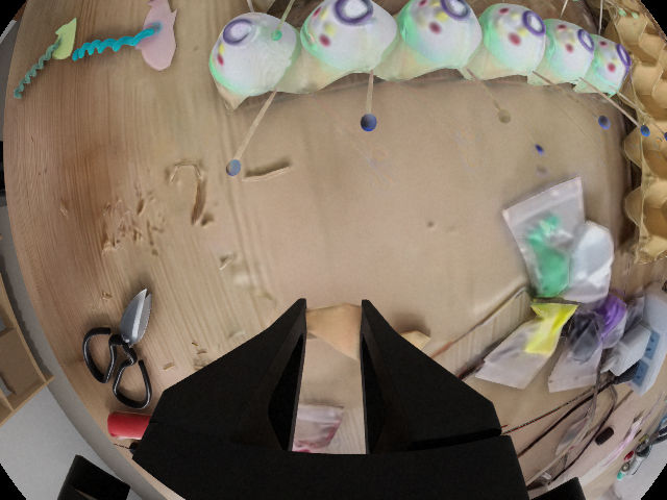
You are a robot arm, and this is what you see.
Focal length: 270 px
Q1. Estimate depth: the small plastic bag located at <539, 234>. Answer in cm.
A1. roughly 13.4 cm

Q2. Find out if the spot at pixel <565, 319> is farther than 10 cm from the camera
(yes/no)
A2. yes

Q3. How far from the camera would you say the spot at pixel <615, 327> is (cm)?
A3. roughly 14.0 cm

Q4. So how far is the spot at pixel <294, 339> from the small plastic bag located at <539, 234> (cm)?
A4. roughly 15.2 cm

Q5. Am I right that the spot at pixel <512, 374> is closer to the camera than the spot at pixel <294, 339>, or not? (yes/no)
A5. no

